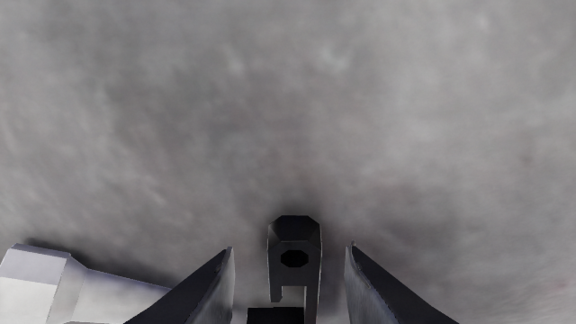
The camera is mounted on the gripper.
Quick one: depth of the spot at (x=86, y=275) (centimeters)? 12.5
Along the viewing direction, how far away is the black hooked bar located at (x=301, y=232) (centimeters)? 11.3
Estimate how far from the lens the spot at (x=70, y=71) is. Use centimeters. 9.0
Estimate, in the real 3D scene, the distance from the spot at (x=550, y=72) to the black hooked bar located at (x=301, y=232). Use centimeters. 7.1
How far would I have to move to get from the spot at (x=447, y=74) to the spot at (x=486, y=139) in a straight line (centimeters)? 2.3
At what distance from the camera does the spot at (x=486, y=139) appear (centimeters)? 10.1
What distance is the spot at (x=165, y=314) from the camera at (centimeters)? 7.7
How far off is the spot at (x=360, y=284) from whoever took this picture (centimeters)? 9.5
